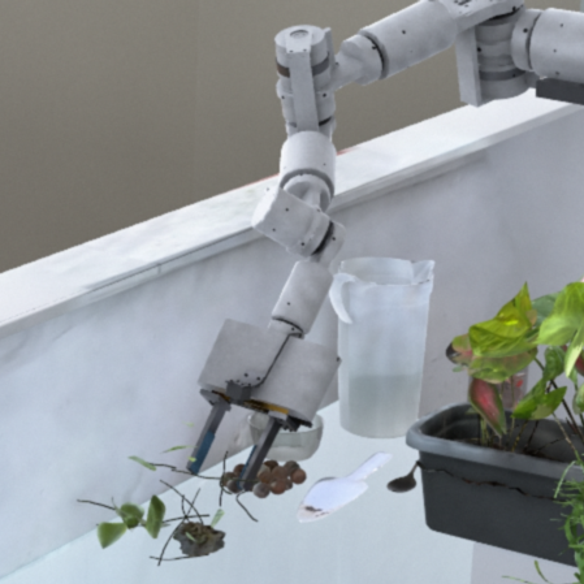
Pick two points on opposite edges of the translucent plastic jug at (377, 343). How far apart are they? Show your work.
Actual size ≈ 25.3 cm
Opposite edges: (372, 438), (382, 257)
Apparent size = sqrt((382 - 372)^2 + (438 - 257)^2) = 181 px
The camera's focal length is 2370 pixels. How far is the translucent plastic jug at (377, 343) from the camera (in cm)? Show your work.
Depth = focal length * actual size / apparent size = 2370 * 25.3 / 181 = 331.3 cm
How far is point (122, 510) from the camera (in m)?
2.90
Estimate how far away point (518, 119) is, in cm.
373.9
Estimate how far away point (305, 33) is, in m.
3.07
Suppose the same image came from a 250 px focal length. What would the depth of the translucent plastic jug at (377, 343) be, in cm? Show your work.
Depth = focal length * actual size / apparent size = 250 * 25.3 / 181 = 34.9 cm
